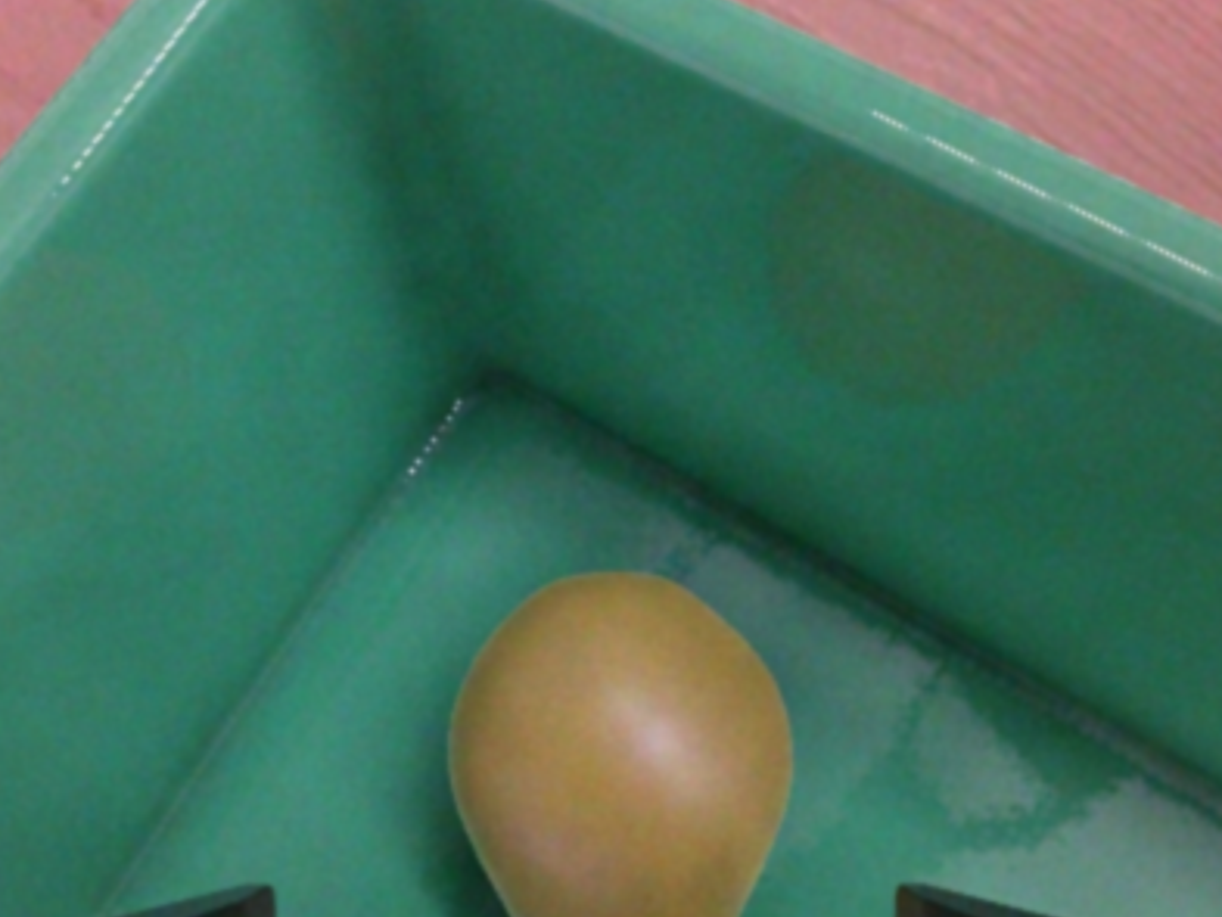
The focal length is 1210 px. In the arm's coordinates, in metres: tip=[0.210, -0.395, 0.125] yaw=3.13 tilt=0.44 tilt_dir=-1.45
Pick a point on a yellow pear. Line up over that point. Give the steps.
Yellow pear: pixel (620, 850)
Where the gripper would land: (597, 895)
Gap right in the image ≈ 0.004 m
Gap up in the image ≈ 0.007 m
Image right, in the arm's axes = (cos(yaw), sin(yaw)) = (cos(3.13), sin(3.13)) = (-1.000, 0.012)
Image up, in the arm's axes = (-sin(yaw), cos(yaw)) = (-0.012, -1.000)
Move = gap right * image right + gap up * image up = 0.004 * (-1.000, 0.012) + 0.007 * (-0.012, -1.000) = (-0.004, -0.007) m
Target = tip + move = (0.210, -0.395) + (-0.004, -0.007) = (0.206, -0.402) m
Length of the move = sqrt((-0.004)^2 + (-0.007)^2) = 0.008 m
Lined up to begin with (within 0.02 m)? 0.008 < 0.02, so yes
